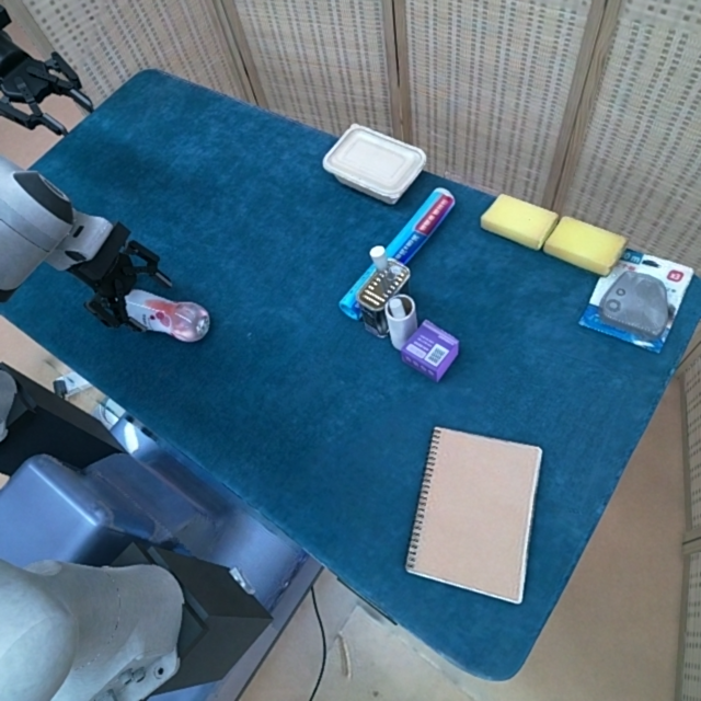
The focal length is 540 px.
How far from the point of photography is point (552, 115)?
48.96 inches

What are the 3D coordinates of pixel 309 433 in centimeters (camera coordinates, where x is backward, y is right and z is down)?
(-85.4, -6.6, 13.2)

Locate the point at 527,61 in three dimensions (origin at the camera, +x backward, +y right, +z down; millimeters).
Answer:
(-1179, 390, -636)

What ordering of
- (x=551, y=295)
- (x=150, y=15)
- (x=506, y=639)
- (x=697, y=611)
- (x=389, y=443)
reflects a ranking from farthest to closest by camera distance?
(x=150, y=15) > (x=697, y=611) > (x=551, y=295) > (x=389, y=443) > (x=506, y=639)

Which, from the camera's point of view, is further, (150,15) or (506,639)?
(150,15)

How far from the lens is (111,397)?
3.096 feet

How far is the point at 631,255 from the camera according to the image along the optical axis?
90.8 centimetres

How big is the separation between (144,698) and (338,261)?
2.410 feet

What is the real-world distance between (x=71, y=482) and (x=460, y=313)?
699 mm

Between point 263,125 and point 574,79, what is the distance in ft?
2.22

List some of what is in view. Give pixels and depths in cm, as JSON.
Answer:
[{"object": "yellow sponge", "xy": [576, 252], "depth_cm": 89.0}, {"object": "brown spiral notebook", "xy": [467, 542], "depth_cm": 73.4}, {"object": "purple box", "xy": [438, 349], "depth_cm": 83.5}, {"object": "blue cling film roll", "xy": [438, 207], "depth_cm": 97.3}]

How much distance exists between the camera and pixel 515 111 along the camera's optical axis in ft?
4.25

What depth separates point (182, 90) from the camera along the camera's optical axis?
1.31 metres

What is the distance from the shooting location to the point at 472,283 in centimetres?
93.4

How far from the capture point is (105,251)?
789mm

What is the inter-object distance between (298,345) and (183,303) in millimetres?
214

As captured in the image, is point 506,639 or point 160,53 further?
point 160,53

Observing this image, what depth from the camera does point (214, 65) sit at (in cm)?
151.5
